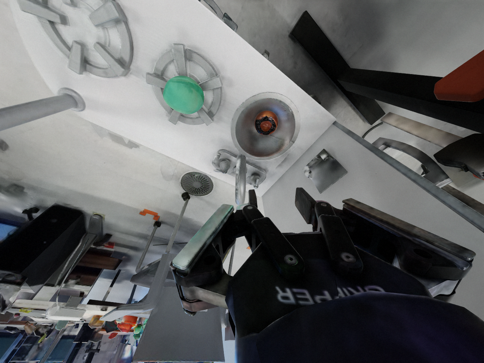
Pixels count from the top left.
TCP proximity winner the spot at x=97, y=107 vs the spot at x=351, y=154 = spot at x=351, y=154
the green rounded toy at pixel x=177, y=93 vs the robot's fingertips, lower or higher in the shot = higher
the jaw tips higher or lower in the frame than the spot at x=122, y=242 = higher
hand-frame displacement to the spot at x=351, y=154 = right by 16.9 cm, then up by 2.3 cm, then forward by 13.4 cm
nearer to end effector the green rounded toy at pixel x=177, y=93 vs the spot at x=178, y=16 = green rounded toy at pixel x=177, y=93
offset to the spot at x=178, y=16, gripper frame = left by 14.0 cm, then up by 23.9 cm, then forward by 16.5 cm
